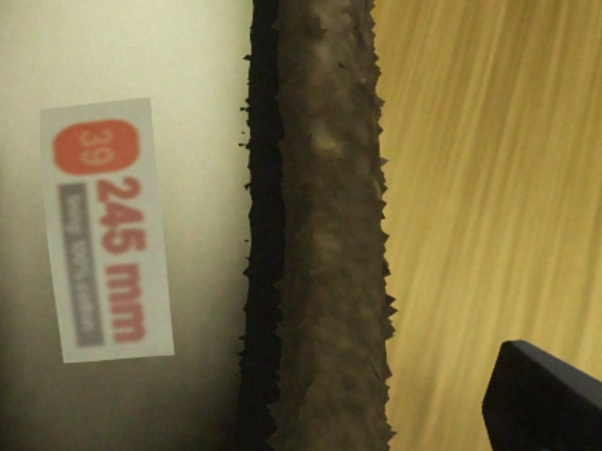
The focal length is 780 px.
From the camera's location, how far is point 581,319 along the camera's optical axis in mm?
177

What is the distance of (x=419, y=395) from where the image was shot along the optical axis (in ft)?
0.54

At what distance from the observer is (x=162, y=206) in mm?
127

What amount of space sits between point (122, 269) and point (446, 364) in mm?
76

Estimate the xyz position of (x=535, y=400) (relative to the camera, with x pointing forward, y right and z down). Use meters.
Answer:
(0.107, 0.029, 0.022)

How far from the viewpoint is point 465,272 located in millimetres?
175

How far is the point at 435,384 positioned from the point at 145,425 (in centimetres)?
6.8

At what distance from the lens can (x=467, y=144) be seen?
0.602 feet

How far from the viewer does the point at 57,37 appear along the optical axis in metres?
0.14

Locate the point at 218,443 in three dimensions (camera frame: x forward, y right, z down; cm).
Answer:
(12.3, -1.3, 3.4)

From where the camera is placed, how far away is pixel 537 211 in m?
0.18

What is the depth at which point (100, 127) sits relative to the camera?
0.13m

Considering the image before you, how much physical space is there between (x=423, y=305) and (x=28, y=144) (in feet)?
0.29

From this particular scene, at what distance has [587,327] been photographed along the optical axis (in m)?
0.18

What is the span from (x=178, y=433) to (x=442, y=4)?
0.12m

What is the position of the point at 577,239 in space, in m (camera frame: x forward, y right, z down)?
(0.182, 0.058, 0.003)
